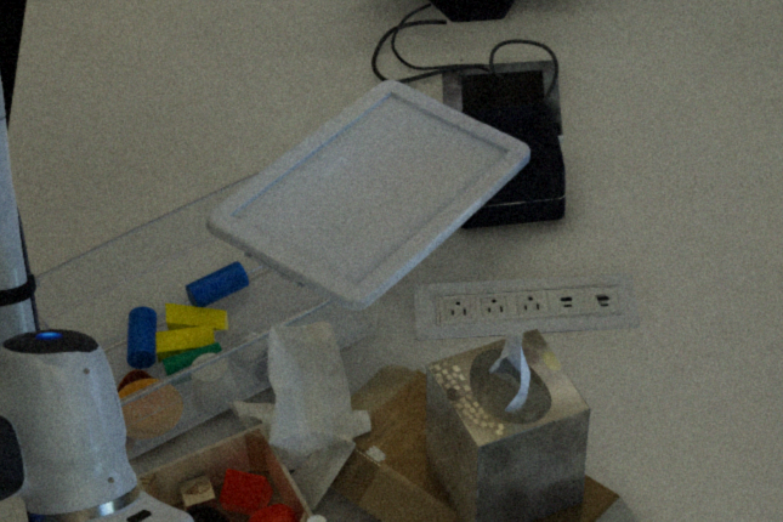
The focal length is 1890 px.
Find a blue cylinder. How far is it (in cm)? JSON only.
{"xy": [202, 288], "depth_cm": 198.6}
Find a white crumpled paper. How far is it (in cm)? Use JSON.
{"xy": [311, 426], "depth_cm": 179.4}
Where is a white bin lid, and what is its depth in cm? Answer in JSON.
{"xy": [397, 209], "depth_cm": 195.6}
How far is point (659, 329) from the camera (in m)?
1.98
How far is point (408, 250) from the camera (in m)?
1.90
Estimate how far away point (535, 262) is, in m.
2.05
